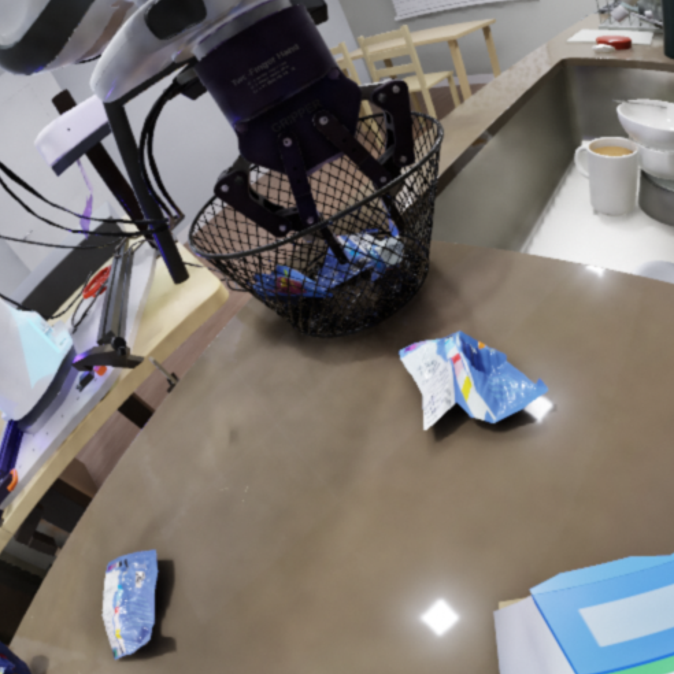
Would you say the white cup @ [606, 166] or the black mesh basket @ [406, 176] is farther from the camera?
The white cup
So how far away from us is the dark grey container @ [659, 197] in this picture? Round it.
50 cm
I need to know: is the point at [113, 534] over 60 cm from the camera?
No
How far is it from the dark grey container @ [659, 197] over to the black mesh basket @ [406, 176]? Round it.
58 cm
